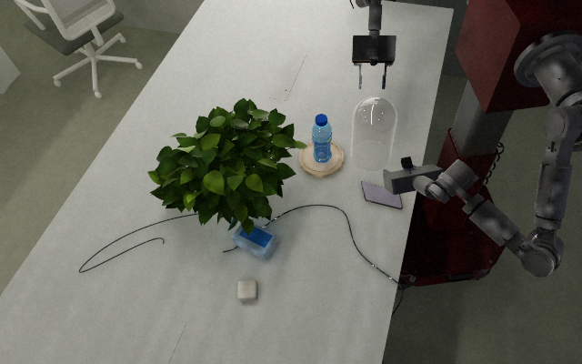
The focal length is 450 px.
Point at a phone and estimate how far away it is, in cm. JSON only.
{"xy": [381, 198], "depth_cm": 154.4}
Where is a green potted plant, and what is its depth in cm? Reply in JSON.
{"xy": [206, 165], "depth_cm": 128.6}
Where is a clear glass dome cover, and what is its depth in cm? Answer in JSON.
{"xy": [376, 145], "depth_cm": 149.5}
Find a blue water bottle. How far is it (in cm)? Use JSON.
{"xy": [323, 149], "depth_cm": 156.9}
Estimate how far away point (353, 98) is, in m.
1.83
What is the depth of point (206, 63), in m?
2.02
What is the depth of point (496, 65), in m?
1.12
